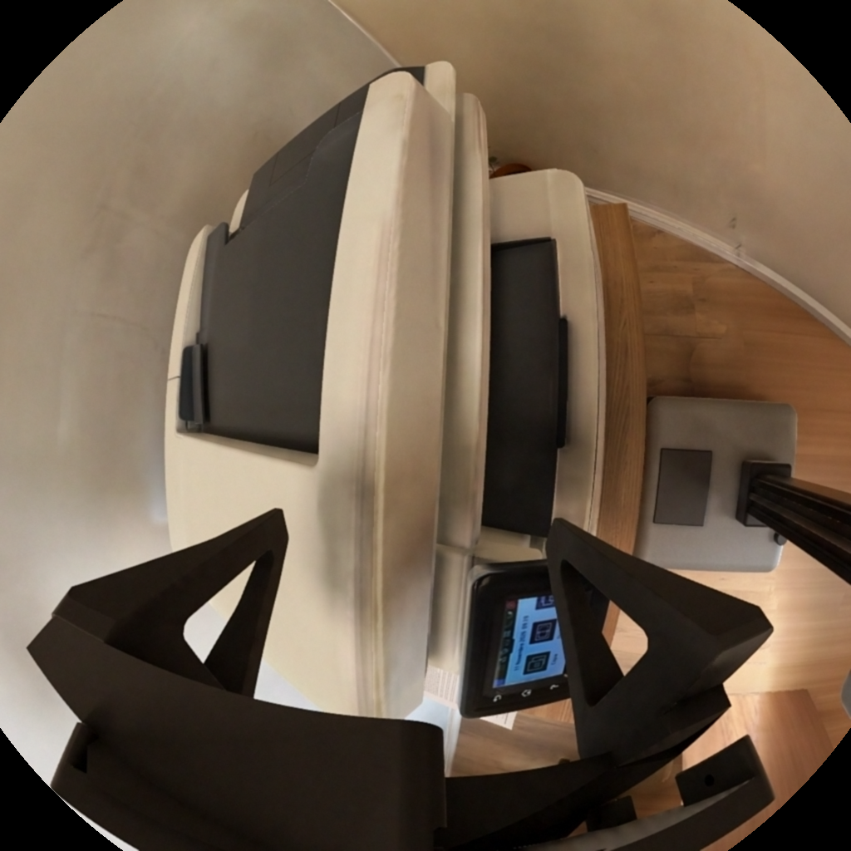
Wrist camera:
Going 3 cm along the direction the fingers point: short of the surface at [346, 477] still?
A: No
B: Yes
A
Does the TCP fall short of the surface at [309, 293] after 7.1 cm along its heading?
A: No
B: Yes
B
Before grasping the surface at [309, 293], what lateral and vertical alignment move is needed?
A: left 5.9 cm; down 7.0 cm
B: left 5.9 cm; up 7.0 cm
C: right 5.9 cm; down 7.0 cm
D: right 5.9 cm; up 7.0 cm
B
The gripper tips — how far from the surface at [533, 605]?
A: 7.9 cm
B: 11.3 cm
A
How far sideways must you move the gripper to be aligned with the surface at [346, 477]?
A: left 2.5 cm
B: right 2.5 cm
A
